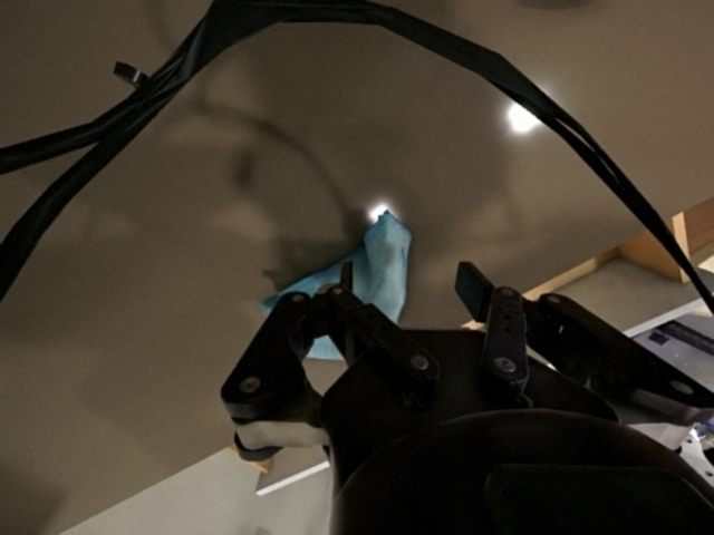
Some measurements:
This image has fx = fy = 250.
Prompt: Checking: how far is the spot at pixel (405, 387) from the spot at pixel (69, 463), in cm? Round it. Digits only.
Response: 66

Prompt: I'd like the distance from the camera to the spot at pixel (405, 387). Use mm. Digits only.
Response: 74

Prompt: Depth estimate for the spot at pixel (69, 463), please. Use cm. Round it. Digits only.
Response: 41

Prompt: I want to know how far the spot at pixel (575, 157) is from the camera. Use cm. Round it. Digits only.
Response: 22

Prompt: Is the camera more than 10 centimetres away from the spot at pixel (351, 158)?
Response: yep

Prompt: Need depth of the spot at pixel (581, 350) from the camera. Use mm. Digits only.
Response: 98

